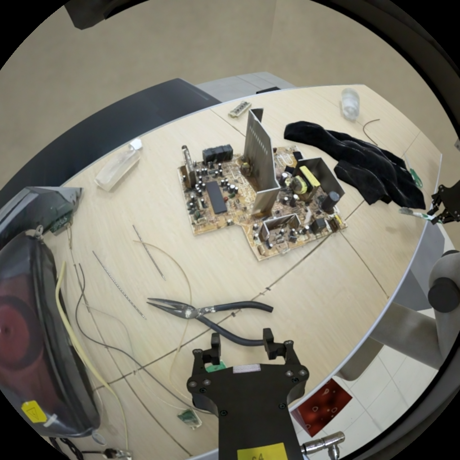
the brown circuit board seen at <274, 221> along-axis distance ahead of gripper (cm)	11.3
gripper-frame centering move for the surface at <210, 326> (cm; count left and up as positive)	3.6, -1.9
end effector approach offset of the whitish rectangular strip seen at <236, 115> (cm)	27.5
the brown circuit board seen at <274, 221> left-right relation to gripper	right
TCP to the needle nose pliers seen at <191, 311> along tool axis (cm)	6.0
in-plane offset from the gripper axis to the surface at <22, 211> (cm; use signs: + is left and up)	35.9, 14.0
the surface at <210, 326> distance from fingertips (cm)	6.5
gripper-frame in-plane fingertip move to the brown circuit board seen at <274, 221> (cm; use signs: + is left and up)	-5.7, 11.0
